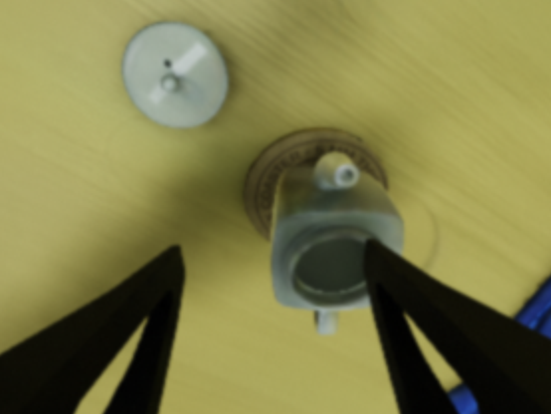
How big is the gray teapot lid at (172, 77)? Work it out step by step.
Actual span ≈ 5.4 cm
Edge pixels: (139, 111), (210, 40)
Span in the image = √((210 − 139)² + (111 − 40)²) = 100 px
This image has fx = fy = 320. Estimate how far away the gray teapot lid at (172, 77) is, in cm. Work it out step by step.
Depth = focal length × actual span ÷ span in the image = 320 × 5.4 ÷ 100 = 17.3 cm
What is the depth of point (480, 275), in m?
0.25
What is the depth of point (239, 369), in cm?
29.7
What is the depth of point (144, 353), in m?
0.09
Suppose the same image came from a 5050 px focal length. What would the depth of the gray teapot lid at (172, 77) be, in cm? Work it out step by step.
Depth = focal length × actual span ÷ span in the image = 5050 × 5.4 ÷ 100 = 272.7 cm
